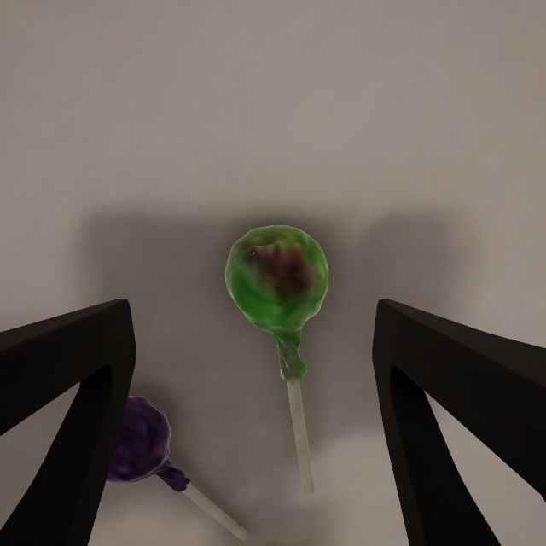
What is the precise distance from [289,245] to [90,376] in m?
0.052

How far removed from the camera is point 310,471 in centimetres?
14.2

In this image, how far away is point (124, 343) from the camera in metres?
0.094

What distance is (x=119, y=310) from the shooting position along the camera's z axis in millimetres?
90

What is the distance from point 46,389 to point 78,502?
23 mm

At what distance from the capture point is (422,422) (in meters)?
0.082

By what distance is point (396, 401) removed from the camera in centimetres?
8.5

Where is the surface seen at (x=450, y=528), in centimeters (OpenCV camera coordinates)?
(2.6, 3.8, 7.1)

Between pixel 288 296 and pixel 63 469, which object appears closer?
pixel 63 469

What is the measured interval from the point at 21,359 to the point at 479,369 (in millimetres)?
54

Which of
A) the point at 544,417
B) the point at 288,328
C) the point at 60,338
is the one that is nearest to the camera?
the point at 544,417

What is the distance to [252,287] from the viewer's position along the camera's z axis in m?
0.113

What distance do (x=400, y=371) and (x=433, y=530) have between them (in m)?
0.026

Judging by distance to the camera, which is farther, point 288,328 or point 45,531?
point 288,328

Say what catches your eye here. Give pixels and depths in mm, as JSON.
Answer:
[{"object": "green lollipop", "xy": [282, 288], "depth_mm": 111}]

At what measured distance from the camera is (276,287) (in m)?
0.111

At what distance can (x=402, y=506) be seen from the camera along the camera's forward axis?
81 millimetres

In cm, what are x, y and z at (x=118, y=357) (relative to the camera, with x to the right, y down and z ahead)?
(-2.9, 1.6, 9.0)
